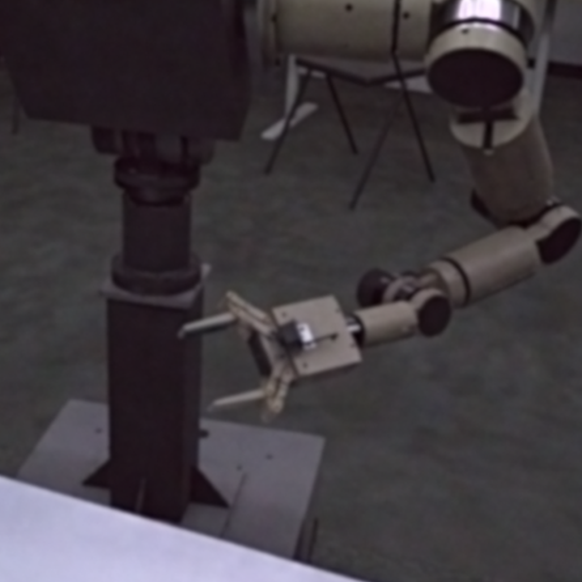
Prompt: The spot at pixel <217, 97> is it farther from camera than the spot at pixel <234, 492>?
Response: no

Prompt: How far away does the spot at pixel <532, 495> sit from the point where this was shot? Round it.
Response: around 2.4 metres

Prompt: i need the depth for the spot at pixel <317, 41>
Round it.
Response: around 1.2 metres

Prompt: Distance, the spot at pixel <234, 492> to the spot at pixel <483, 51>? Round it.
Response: around 0.9 metres

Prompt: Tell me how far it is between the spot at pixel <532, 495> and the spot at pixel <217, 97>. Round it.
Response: around 1.4 metres

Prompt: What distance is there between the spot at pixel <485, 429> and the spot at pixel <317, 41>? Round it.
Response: around 1.6 metres

